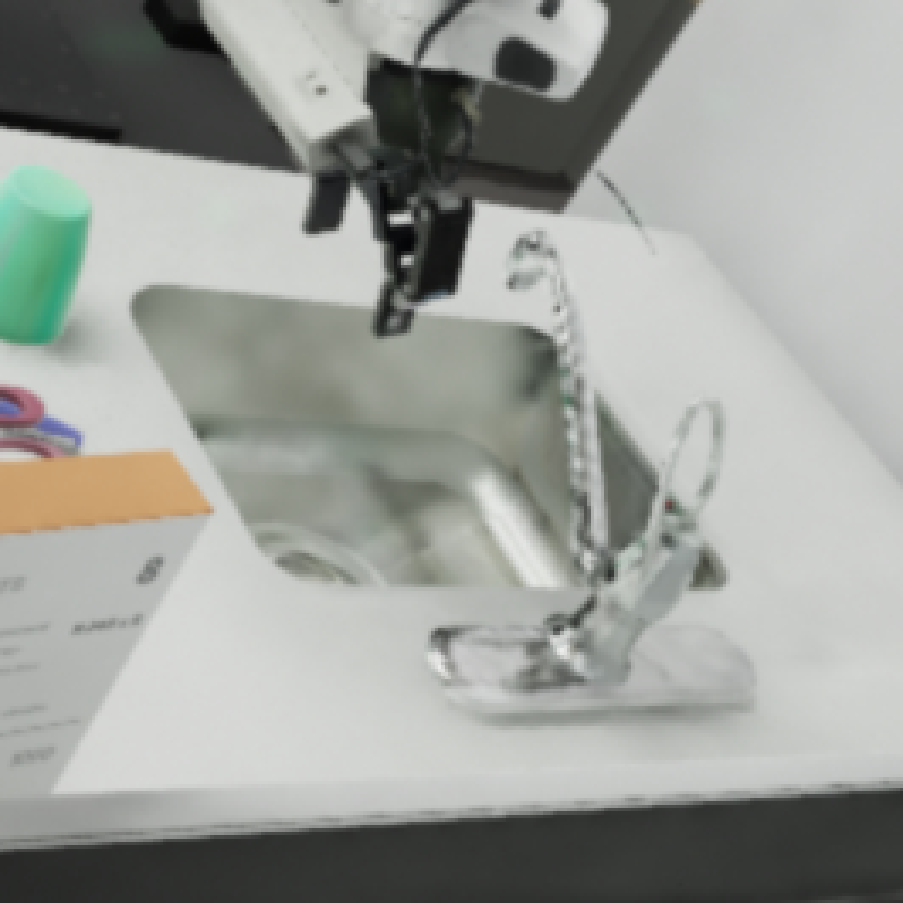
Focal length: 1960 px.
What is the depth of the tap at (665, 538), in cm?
105.5
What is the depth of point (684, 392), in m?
1.431
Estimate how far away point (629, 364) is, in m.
1.424
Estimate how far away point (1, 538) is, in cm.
68.0
